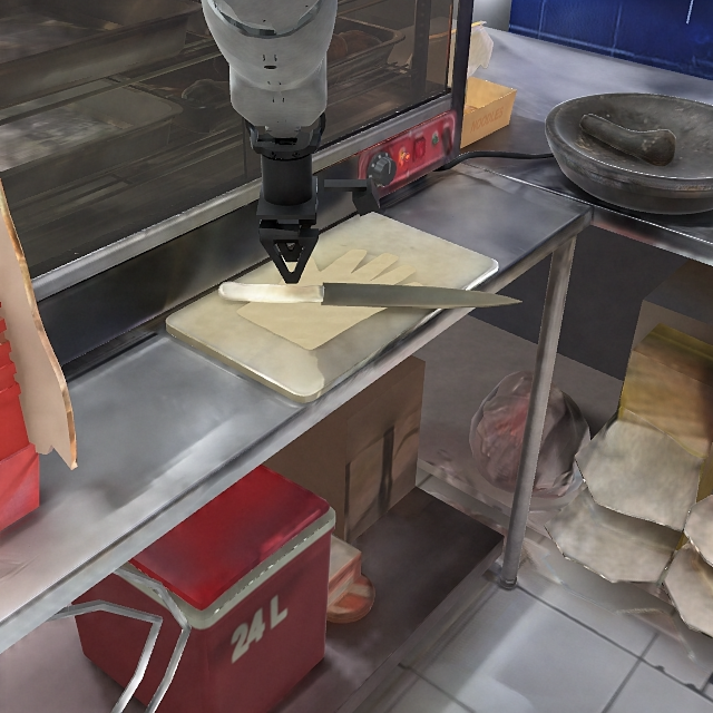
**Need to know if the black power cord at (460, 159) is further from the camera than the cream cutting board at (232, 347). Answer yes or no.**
yes

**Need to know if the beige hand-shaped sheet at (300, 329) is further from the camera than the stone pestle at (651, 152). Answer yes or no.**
no

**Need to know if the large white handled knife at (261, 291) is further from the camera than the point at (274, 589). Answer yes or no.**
no

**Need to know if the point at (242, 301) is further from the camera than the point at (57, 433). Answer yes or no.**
yes

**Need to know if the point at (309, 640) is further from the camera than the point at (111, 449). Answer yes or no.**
yes

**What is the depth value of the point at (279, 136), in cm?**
101.1

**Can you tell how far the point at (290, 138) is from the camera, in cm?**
105.0

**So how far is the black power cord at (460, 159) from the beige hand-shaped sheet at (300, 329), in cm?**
51.5

